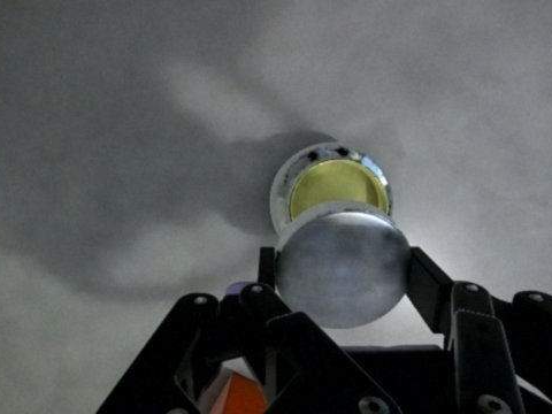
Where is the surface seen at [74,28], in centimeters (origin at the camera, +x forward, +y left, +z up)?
(24.9, 14.5, 12.9)

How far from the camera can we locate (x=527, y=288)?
26.3 cm

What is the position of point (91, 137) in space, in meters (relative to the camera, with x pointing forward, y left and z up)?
(0.256, 0.137, 0.052)

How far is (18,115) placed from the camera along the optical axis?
0.26m

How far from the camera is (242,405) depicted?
9.38 inches

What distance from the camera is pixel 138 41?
0.25 meters

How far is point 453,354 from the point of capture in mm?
90

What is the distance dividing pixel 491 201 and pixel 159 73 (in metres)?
0.27

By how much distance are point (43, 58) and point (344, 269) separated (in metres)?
0.26

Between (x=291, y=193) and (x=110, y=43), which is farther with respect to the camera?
(x=110, y=43)

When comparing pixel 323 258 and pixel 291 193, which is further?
pixel 291 193

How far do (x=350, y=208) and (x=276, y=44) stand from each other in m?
0.16

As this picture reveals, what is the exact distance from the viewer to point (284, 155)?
0.26 m

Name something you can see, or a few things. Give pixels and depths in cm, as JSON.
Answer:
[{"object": "silver lid", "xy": [345, 246], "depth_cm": 15.0}]

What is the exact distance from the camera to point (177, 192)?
259 millimetres

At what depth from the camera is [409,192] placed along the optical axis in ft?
0.84

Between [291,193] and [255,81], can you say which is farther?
[255,81]

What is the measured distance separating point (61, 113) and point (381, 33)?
24.2 cm
